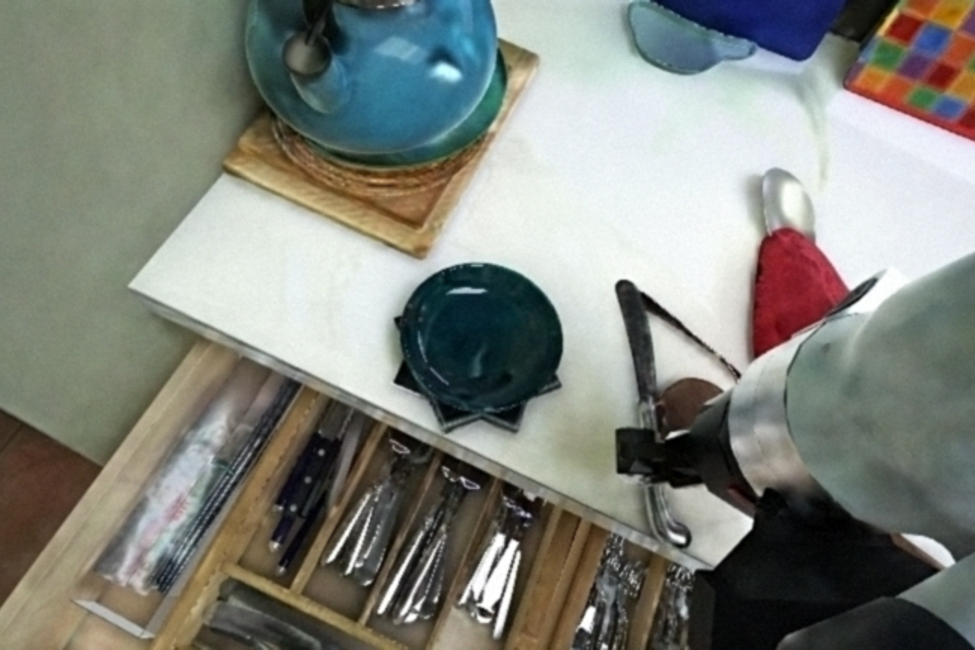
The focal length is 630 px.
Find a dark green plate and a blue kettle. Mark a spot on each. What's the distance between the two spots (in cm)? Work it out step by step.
Dark green plate: pixel (500, 358), depth ≈ 50.5 cm
Blue kettle: pixel (384, 66), depth ≈ 46.0 cm
Offset in the image plane ≈ 23.2 cm
Depth offset = 50.5 − 46.0 = 4.5 cm
Distance = √(offset in the image plane² + depth offset²) = √(23.2² + 4.5²) = 23.6 cm
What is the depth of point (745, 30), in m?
0.724
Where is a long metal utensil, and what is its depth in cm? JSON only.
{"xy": [641, 345], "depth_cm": 53.6}
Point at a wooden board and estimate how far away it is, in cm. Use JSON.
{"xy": [459, 182], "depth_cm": 58.1}
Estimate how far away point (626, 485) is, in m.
0.486
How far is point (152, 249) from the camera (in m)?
0.521
